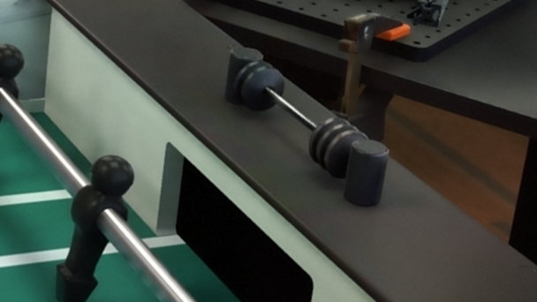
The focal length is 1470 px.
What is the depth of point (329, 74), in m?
1.476
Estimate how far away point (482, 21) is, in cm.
151.1
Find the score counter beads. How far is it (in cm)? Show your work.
Pixel: (253, 86)
Opposite edges: (244, 105), (273, 67)
Size in pixels = √((273 - 244)² + (105 - 67)²) = 48 px
Physical size ≈ 3.3 cm
Depth = focal length × physical size / size in pixels = 1470 × 3.3 / 48 = 101.1 cm
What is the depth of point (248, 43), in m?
1.437
